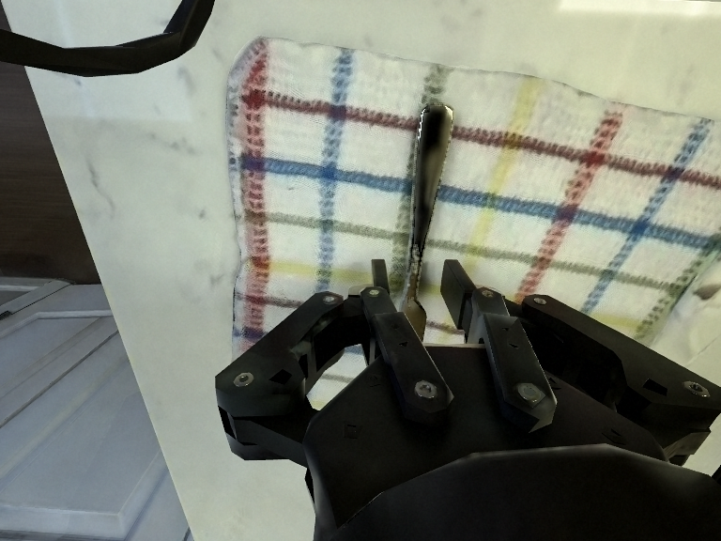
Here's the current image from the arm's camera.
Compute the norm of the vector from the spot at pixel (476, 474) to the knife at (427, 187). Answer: 5.5 in
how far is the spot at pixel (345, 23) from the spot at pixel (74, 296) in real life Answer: 57.1 in
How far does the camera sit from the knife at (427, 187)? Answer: 6.2 in
